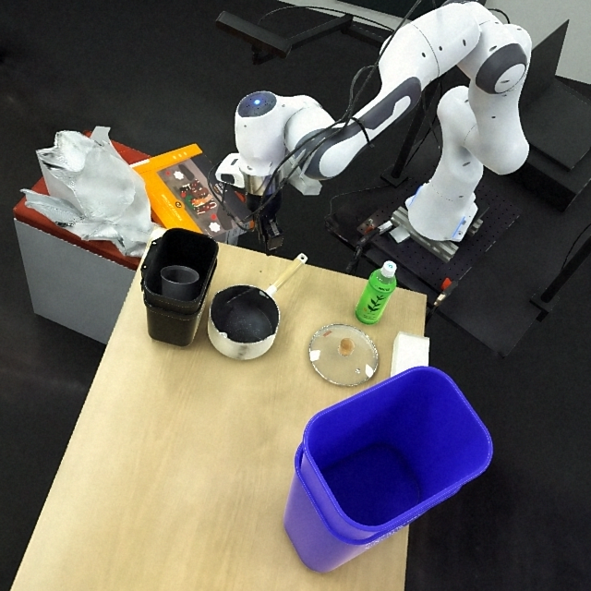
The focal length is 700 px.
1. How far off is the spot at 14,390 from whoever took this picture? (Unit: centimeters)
Estimated at 228 cm.
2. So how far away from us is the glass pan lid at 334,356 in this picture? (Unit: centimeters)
Depth: 166 cm.
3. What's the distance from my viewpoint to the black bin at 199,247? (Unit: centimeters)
Somewhere near 159 cm.
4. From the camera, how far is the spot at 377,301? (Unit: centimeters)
It's about 167 cm away.
